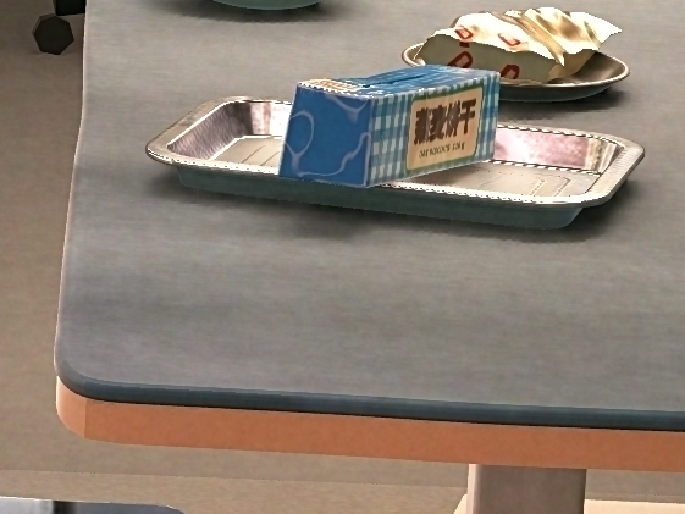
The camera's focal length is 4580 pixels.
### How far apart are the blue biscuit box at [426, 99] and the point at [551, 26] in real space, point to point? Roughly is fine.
0.4 m.

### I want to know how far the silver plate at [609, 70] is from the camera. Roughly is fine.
2.7 m.

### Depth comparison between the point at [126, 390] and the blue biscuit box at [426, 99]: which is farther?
The blue biscuit box at [426, 99].

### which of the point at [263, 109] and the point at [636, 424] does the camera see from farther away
The point at [263, 109].

